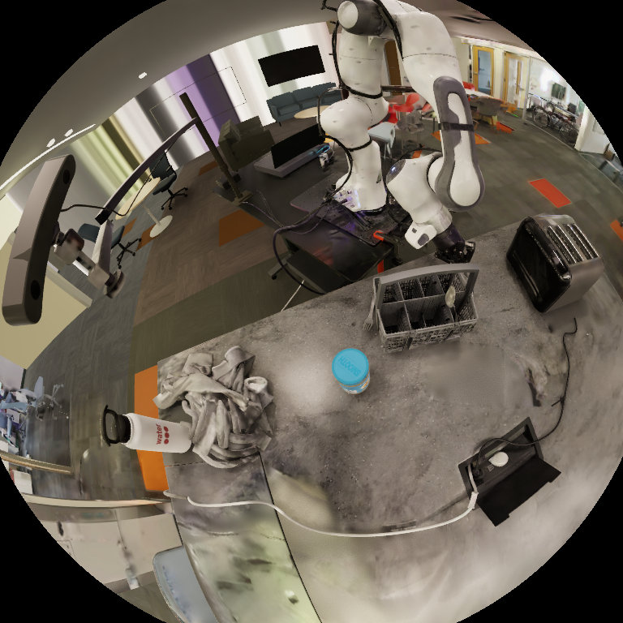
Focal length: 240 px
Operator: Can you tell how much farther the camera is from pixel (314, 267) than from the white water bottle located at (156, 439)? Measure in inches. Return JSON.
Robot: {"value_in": 47.1}
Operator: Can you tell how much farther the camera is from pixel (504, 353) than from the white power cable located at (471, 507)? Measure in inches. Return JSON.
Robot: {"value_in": 6.7}
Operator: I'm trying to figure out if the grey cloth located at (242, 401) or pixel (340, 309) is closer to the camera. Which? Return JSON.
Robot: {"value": "grey cloth located at (242, 401)"}
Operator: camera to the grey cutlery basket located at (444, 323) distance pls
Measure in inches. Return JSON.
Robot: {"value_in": 19.0}
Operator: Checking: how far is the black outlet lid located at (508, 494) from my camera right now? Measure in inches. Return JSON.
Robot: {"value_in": 11.0}
